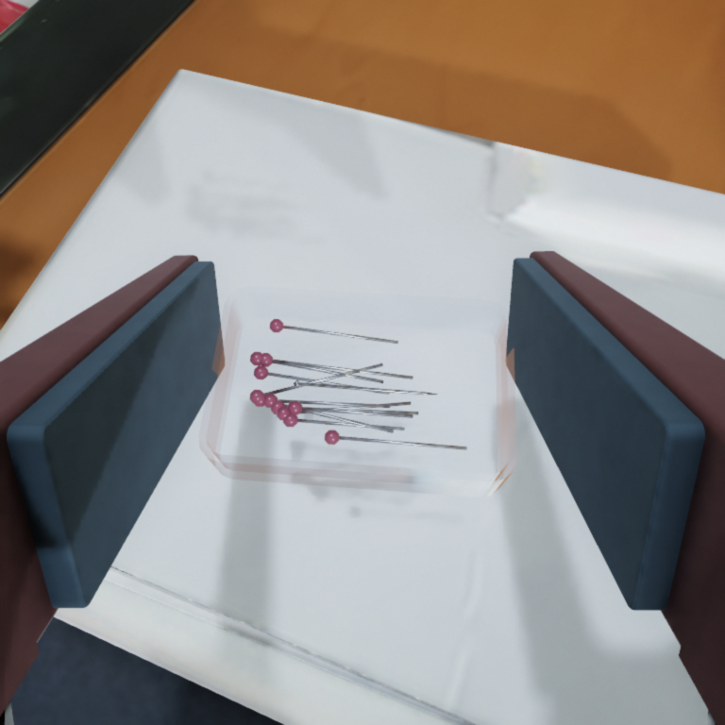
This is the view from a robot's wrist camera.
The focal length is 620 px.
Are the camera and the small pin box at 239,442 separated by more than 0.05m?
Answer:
yes
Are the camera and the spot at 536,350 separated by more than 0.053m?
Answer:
yes
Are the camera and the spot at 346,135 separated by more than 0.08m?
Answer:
yes
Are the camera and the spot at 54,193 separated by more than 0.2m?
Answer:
yes
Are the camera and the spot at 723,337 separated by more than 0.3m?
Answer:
no
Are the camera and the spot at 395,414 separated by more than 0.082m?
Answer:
yes
